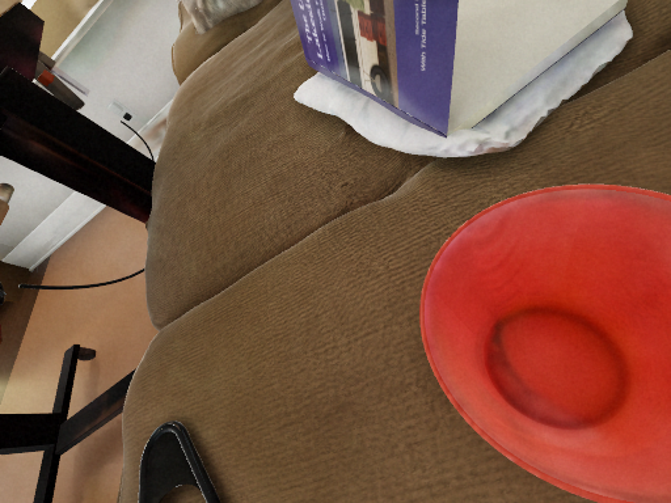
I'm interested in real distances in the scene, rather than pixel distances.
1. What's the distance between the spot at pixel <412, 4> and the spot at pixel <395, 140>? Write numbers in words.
three inches
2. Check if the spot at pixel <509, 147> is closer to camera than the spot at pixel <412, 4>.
no
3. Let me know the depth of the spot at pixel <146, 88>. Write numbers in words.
sixty inches
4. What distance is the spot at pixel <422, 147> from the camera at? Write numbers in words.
eight inches
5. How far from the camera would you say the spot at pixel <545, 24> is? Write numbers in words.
eight inches
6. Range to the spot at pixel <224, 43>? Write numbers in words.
twenty-three inches
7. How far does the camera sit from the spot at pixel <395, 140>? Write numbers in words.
nine inches
